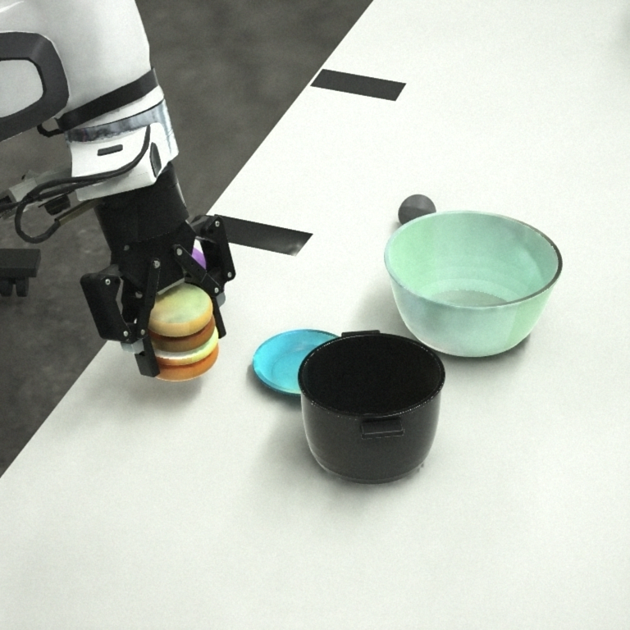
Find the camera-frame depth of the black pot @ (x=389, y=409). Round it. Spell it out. One hundred thirty-seven centimetres
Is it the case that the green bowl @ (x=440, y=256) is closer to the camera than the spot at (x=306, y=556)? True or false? False
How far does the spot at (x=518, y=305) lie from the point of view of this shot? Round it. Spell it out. One hundred thirty-eight centimetres
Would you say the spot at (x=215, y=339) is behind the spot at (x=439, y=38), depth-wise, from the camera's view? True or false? False
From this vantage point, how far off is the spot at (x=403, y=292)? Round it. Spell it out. One hundred forty-one centimetres
